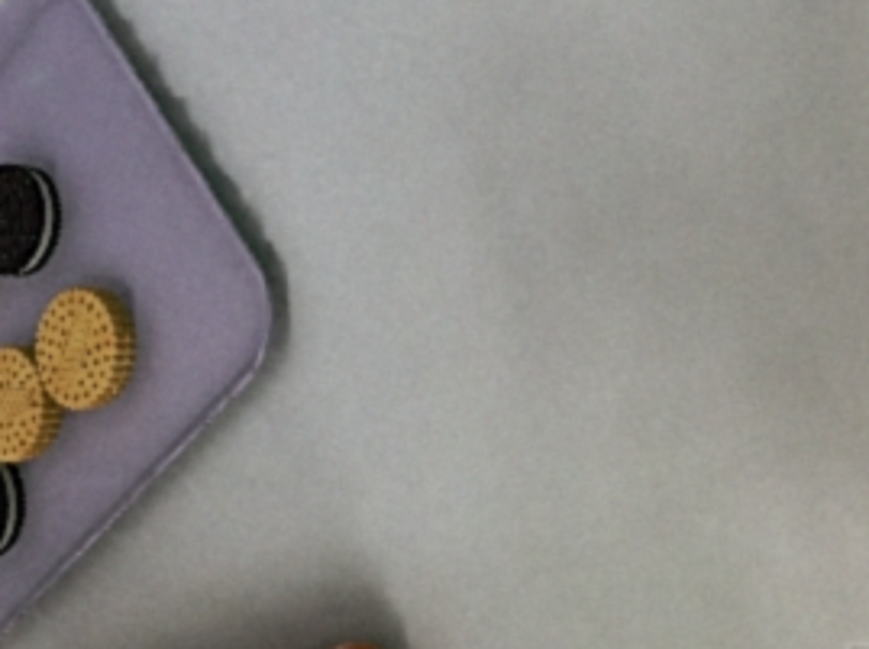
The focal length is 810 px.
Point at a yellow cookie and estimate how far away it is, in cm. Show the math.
Position in the image: (88, 337)
Edge pixels: (87, 288), (87, 410)
Size in pixels = 410 - 288 = 122 px
Actual size: about 4.8 cm
Distance = focal length * actual size / size in pixels = 810 * 4.8 / 122 = 31.9 cm
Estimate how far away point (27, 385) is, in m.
0.338
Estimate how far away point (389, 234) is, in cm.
27.9
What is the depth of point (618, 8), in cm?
24.6
